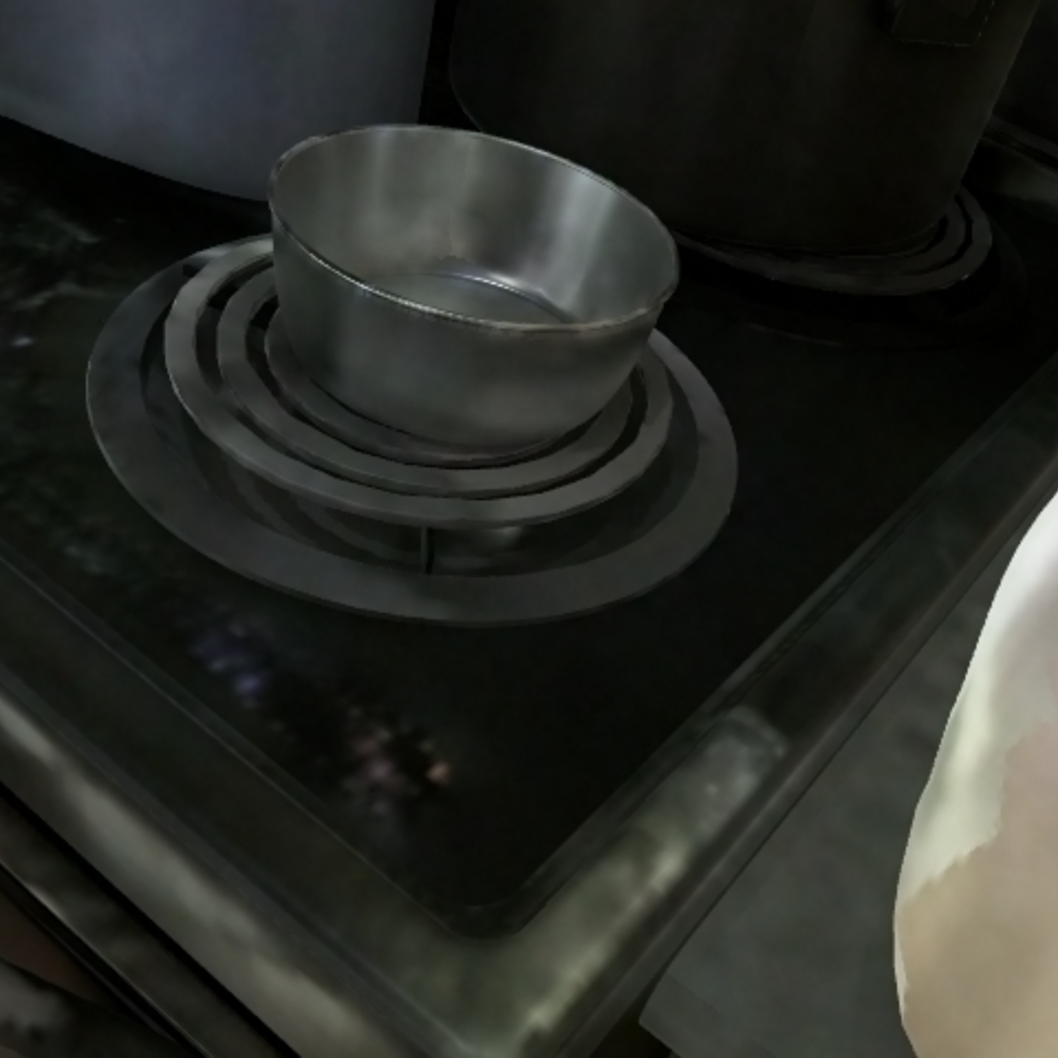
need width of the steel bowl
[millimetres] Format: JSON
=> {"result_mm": 97}
